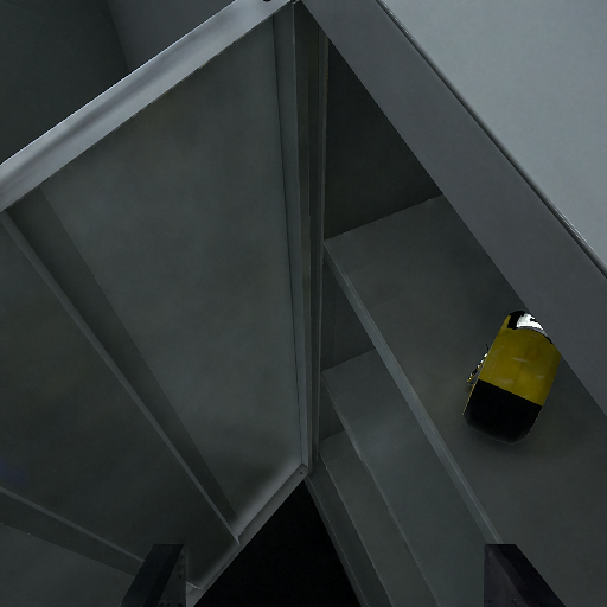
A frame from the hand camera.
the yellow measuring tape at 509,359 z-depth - 412 millimetres
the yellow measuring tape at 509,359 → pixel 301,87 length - 223 millimetres
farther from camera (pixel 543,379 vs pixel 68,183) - pixel 543,379
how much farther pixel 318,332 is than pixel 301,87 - 328 millimetres
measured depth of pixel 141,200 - 318 millimetres
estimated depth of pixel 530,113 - 186 millimetres
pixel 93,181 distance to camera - 283 millimetres
